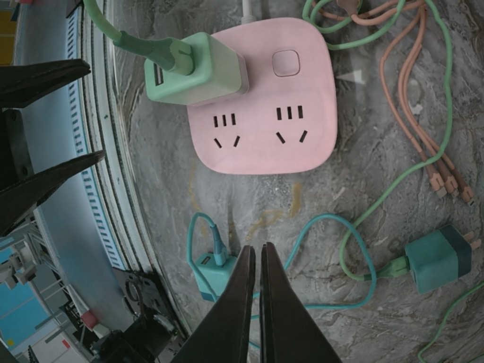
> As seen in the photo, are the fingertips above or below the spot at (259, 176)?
Below.
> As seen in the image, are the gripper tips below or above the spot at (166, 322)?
Above.
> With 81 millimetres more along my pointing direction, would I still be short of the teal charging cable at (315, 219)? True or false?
False.
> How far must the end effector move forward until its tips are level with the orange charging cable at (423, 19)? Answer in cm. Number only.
7.2
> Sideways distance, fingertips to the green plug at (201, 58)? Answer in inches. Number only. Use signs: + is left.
1.0
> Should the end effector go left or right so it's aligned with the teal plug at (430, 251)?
right
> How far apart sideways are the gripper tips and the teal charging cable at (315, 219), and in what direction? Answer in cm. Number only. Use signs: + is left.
-4.8
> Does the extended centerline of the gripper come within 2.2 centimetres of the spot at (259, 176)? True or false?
True.
